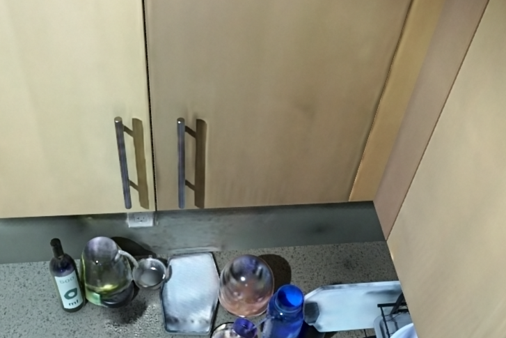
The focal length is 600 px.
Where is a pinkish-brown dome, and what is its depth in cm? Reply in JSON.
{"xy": [244, 274], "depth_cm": 154.6}
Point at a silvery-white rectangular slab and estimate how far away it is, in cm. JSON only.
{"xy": [186, 306], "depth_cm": 163.8}
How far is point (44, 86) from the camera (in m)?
0.85
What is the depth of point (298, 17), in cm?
82.9
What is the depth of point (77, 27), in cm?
79.1
